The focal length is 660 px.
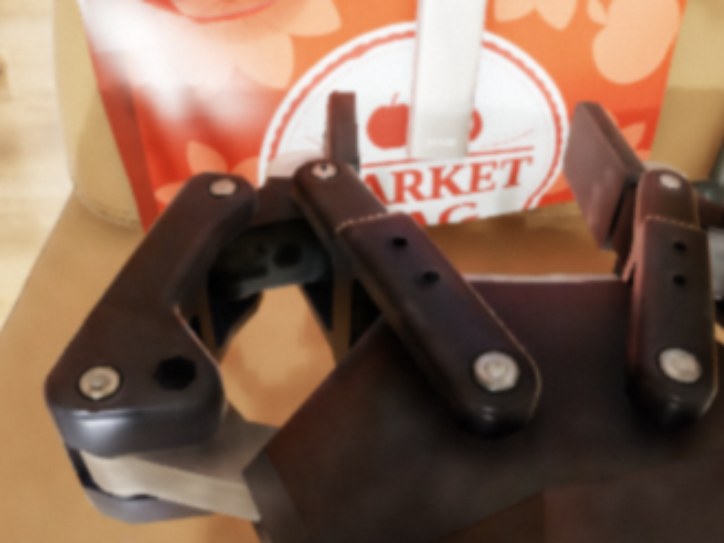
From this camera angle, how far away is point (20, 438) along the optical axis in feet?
0.738

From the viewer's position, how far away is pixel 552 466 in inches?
2.91

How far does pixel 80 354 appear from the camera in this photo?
0.269 ft

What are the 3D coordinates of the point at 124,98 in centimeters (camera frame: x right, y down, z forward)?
(-11.1, -8.0, 28.8)

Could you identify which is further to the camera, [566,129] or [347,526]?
[566,129]

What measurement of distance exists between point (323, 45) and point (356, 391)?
0.233m

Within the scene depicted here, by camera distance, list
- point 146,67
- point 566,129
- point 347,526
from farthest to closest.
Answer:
point 566,129, point 146,67, point 347,526

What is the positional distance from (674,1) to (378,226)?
10.55 inches

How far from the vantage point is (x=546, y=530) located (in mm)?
45

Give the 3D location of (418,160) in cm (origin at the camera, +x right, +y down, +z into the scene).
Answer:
(2.8, -5.6, 32.9)

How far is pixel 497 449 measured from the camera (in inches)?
2.98

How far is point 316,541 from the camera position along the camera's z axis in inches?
2.59

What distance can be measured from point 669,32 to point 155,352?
1.021 feet

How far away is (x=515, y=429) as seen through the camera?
3.02 inches

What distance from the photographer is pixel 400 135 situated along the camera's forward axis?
319mm

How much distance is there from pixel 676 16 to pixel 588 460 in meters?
0.293

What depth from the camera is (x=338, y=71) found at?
0.961ft

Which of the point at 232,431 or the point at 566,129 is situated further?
the point at 566,129

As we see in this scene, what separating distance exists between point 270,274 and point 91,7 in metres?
0.199

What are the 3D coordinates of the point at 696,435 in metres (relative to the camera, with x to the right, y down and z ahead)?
(0.043, 0.022, 0.077)

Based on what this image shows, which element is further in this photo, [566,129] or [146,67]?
[566,129]

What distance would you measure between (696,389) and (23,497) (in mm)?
215

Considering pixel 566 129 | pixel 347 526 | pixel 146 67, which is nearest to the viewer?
pixel 347 526
